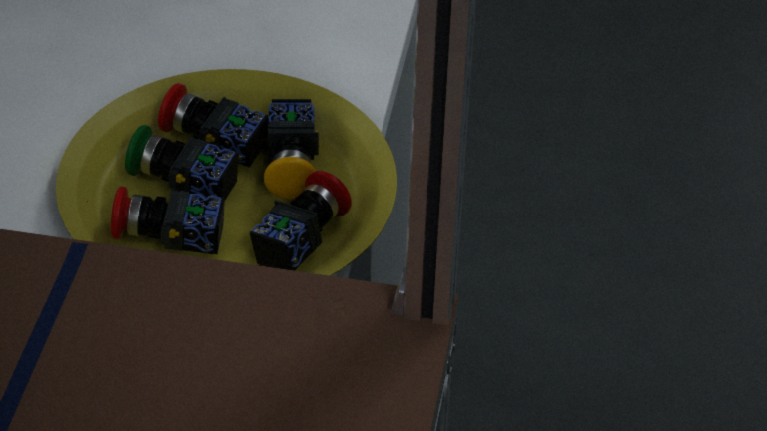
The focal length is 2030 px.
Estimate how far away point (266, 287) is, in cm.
134.2
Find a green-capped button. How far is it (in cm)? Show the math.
Position in the image: (158, 152)
Endpoints: (127, 144), (236, 181)
Size in pixels = sqrt((236 - 127)^2 + (181 - 144)^2) = 115 px
Real size: about 8.5 cm
Distance = focal length * real size / size in pixels = 2030 * 8.5 / 115 = 150.0 cm
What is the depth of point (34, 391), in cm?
127.2
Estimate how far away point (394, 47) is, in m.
1.649
